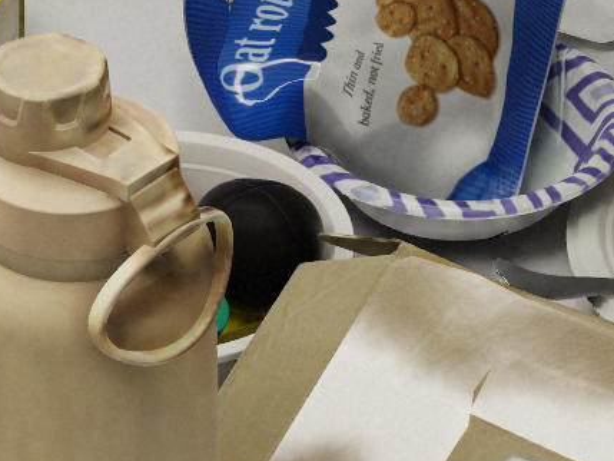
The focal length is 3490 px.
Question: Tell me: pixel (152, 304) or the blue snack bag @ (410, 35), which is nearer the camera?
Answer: pixel (152, 304)

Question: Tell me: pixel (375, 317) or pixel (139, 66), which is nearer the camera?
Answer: pixel (375, 317)

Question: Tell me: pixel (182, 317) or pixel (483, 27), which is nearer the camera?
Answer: pixel (182, 317)

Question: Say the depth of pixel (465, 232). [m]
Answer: 1.48 meters

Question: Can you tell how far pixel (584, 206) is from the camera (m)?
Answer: 1.48 meters

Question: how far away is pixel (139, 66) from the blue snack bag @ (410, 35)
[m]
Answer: 0.16 meters

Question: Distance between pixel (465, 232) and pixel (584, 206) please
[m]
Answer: 0.05 meters

